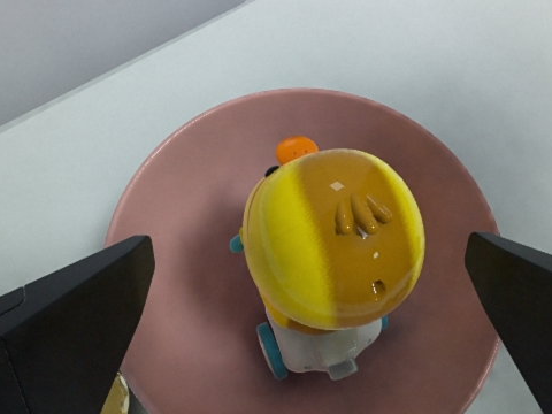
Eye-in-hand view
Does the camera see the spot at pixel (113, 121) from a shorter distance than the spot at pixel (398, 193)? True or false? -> False
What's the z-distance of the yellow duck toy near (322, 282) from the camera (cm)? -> About 9.2 cm
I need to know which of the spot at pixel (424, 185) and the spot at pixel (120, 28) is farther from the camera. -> The spot at pixel (120, 28)
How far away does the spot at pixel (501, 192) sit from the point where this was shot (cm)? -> About 23.6 cm
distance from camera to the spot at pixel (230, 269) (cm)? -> About 21.1 cm
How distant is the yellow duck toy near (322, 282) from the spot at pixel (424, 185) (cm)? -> About 10.8 cm
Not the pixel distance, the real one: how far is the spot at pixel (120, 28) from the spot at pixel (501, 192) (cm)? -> About 26.1 cm
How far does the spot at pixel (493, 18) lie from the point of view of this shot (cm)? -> About 29.3 cm
